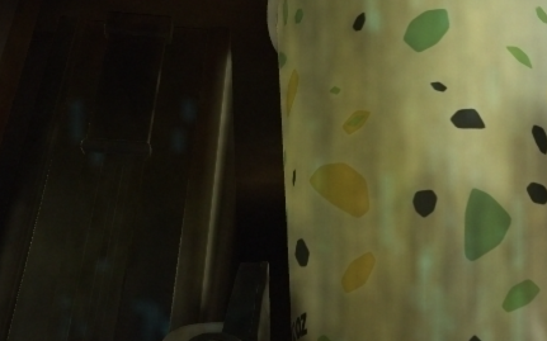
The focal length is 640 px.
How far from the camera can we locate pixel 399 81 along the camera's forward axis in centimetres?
13.1

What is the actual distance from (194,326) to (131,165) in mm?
56

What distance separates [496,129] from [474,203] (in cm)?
1.7

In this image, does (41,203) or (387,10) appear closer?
(387,10)

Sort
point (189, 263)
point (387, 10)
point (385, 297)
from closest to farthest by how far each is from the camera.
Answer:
point (385, 297), point (387, 10), point (189, 263)

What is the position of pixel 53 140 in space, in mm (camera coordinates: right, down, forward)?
(-60, -8, 180)

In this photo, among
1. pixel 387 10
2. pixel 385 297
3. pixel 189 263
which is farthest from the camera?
pixel 189 263

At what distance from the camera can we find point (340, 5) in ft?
0.481

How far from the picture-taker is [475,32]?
0.134 m

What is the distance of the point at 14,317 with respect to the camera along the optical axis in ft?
0.509

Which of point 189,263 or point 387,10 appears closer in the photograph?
point 387,10

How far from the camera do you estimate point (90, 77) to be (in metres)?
0.186

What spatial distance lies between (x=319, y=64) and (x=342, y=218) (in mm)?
39

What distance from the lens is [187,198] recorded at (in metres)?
0.169

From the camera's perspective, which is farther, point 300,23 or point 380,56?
point 300,23

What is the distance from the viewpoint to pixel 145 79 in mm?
183

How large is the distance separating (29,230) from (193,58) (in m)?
0.066

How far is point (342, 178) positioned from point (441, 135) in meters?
0.022

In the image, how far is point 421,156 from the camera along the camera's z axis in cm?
12.4

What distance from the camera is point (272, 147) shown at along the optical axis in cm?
26.1

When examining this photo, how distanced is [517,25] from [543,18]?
0.012 m

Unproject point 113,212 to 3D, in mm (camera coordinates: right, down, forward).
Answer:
(-40, 10, 165)

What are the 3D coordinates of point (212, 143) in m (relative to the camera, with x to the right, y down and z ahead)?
(-0.016, -0.007, 0.176)
